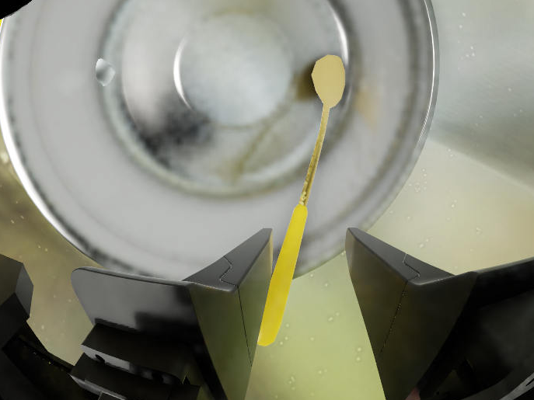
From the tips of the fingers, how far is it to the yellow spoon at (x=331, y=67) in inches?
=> around 5.2 in
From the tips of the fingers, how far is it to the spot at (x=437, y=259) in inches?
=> around 3.7 in
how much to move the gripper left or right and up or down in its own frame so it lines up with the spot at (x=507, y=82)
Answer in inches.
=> right 5.0 in, up 3.4 in
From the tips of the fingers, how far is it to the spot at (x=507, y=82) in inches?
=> around 6.1 in
